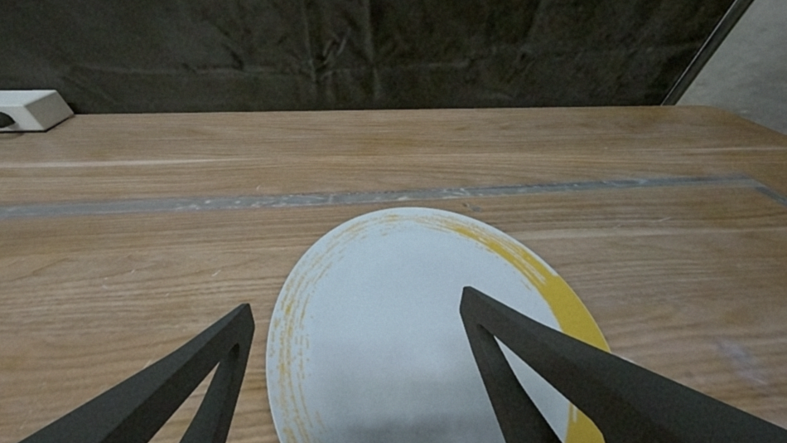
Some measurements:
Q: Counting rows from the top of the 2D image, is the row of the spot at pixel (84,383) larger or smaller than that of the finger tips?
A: Larger
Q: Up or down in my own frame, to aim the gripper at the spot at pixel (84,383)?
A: Down
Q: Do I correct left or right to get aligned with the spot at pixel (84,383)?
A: Left
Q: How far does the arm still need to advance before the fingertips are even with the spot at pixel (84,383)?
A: 1.9 inches
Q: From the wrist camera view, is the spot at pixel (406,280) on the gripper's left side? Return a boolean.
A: False
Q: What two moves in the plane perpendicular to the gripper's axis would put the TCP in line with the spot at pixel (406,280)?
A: Right: 2.0 inches, then down: 3.2 inches
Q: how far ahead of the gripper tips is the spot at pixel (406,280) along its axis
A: 4.5 inches
